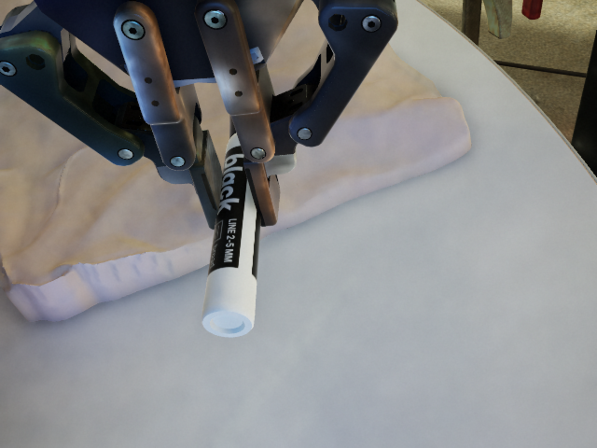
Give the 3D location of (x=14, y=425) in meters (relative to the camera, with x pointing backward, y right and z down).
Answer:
(-0.299, -0.125, 0.088)

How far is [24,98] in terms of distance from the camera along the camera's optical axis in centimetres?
22.3

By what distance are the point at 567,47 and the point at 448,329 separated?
54.97 inches

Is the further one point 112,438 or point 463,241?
point 463,241

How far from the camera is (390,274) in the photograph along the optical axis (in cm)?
31.9

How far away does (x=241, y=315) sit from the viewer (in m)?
0.23

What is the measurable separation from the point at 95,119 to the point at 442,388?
0.560 feet

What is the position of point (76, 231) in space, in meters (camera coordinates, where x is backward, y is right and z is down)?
(-0.341, -0.111, 0.004)

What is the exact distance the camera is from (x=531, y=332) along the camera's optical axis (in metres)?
0.29

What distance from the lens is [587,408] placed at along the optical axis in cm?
26.5

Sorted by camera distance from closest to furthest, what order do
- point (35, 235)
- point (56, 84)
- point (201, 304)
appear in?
point (56, 84), point (201, 304), point (35, 235)

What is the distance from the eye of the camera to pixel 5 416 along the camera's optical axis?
0.30 metres

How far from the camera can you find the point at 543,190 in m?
0.34

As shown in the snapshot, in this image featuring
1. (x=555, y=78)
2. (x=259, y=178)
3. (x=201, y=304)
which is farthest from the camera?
(x=555, y=78)

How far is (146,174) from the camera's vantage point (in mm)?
362

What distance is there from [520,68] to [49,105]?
1.41m

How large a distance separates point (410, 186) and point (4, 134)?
0.26m

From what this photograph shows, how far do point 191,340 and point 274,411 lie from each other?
0.179 ft

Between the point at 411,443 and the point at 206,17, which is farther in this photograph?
the point at 411,443

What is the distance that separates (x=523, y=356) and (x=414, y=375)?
0.150 ft

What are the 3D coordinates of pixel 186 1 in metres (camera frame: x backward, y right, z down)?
(-0.197, -0.033, -0.064)

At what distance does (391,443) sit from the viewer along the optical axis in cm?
26.8

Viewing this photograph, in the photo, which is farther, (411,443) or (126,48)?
(411,443)
